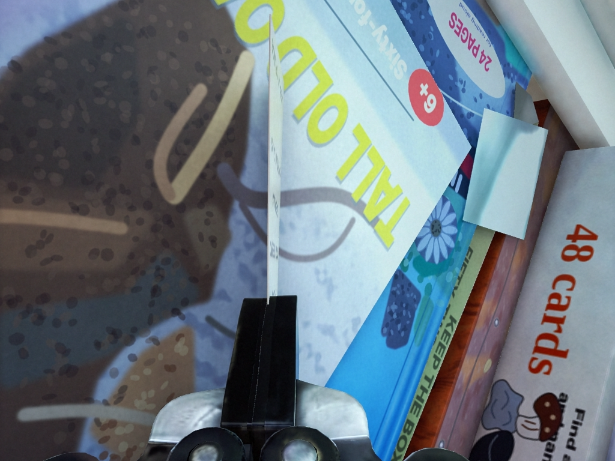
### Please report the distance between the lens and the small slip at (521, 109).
The depth is 25.9 cm.

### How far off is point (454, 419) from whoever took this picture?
Around 23.4 cm.

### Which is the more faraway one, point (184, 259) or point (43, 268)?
Point (184, 259) is the farther one.

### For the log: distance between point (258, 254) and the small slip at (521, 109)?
Best guess: 16.7 cm.

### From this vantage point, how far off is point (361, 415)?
Depth: 9.1 cm.

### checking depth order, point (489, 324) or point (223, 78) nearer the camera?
Looks like point (223, 78).

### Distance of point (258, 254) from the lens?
Looks like 16.1 cm.

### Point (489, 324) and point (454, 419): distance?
About 4.8 cm.

